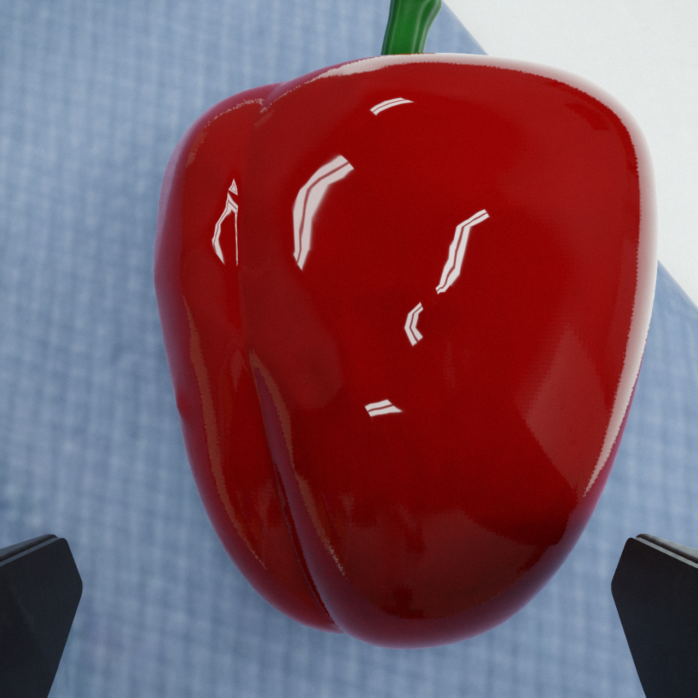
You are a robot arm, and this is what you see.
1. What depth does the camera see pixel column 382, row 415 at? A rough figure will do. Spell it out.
nine centimetres
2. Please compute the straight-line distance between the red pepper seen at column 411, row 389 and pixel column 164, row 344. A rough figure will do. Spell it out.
four centimetres
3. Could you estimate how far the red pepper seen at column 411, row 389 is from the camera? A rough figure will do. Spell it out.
nine centimetres
